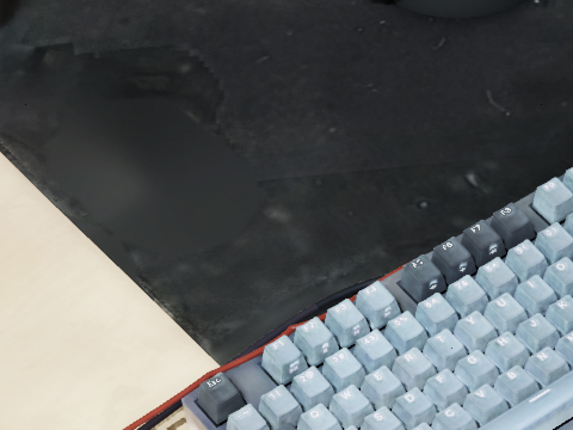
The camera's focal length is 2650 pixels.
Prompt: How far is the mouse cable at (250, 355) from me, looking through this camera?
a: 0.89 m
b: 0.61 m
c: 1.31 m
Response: c: 1.31 m

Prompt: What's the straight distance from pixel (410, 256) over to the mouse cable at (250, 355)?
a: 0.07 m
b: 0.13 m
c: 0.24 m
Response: b: 0.13 m

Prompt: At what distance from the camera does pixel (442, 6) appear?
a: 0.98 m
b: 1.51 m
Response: b: 1.51 m

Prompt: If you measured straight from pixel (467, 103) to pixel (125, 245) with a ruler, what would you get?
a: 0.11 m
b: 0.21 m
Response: b: 0.21 m

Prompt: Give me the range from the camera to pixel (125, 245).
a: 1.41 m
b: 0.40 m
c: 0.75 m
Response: a: 1.41 m

